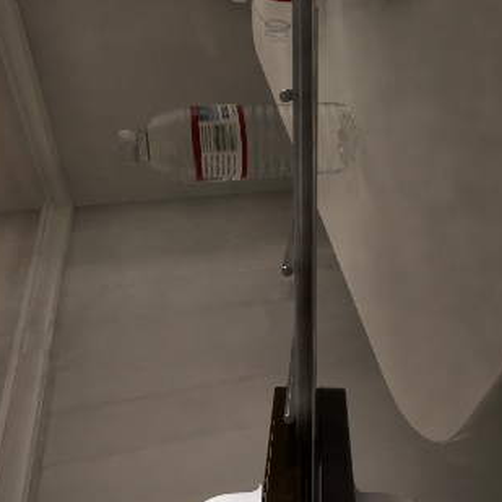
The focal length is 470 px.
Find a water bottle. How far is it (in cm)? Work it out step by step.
Position in the image: (189, 135)
Endpoints: (213, 105), (215, 181)
Span in the image = sqrt((215 - 213)**2 + (181 - 105)**2) = 76 px
True span ~ 6.2 cm
Distance from the camera = focal length * true span / span in the image = 470 * 6.2 / 76 = 38.3 cm
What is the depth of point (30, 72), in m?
0.912
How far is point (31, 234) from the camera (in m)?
1.052
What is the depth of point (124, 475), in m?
0.717
